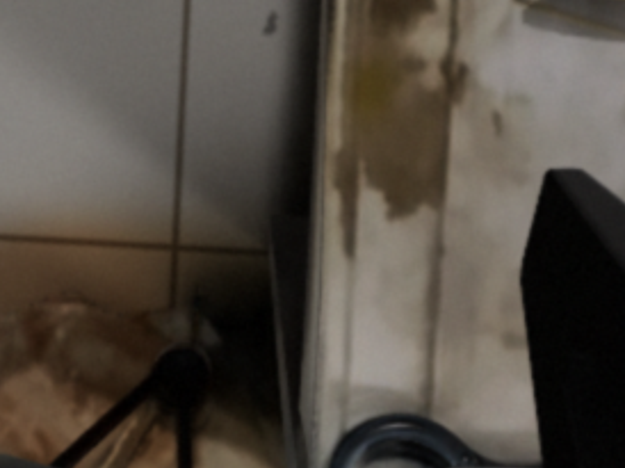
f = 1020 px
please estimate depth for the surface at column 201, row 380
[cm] 86 cm
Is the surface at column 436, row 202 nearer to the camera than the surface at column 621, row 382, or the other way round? the surface at column 621, row 382
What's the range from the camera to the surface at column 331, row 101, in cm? 27 cm
